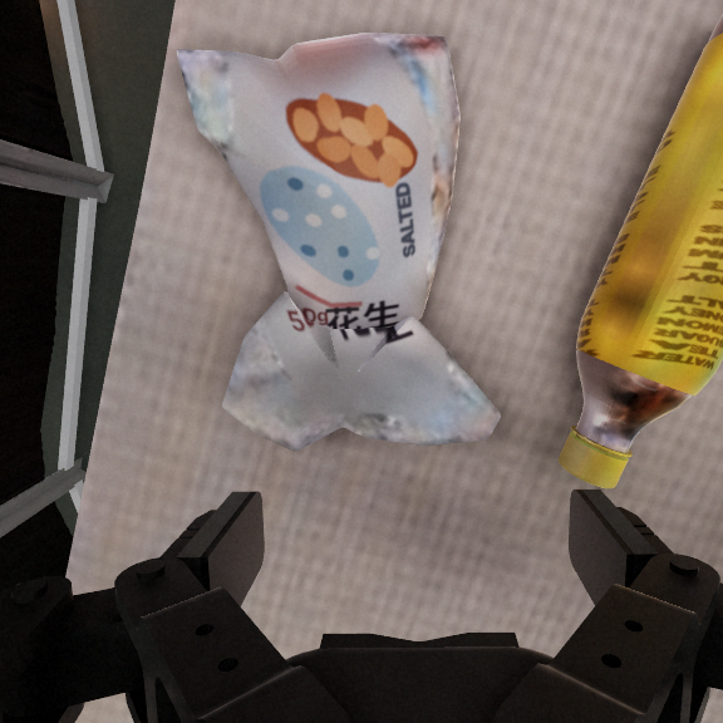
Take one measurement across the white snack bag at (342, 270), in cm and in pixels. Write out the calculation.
Actual span ≈ 16.9 cm
Edges: (313, 40), (364, 436)
Span in the image = √((364 − 313)² + (436 − 40)²) = 399 px
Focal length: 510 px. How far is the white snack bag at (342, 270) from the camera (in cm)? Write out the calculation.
Distance from the camera = focal length × actual span / span in the image = 510 × 16.9 / 399 = 21.6 cm
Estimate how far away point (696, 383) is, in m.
0.21
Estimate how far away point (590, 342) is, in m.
0.22
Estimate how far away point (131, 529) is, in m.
0.27
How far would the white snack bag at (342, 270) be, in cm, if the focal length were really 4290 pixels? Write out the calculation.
Distance from the camera = focal length × actual span / span in the image = 4290 × 16.9 / 399 = 181.7 cm
